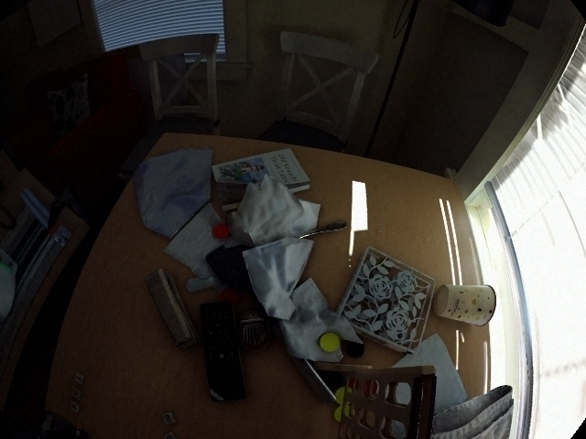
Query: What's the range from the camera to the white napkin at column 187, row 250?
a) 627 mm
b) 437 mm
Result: b
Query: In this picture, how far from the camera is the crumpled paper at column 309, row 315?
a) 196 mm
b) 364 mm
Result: b
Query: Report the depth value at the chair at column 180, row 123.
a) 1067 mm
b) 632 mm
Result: a
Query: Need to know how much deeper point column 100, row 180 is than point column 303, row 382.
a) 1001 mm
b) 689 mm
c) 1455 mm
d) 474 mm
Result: b
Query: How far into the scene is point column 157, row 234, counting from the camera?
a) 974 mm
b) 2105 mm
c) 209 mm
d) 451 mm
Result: d
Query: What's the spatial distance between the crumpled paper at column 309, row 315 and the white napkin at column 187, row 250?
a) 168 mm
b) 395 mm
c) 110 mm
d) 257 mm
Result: d
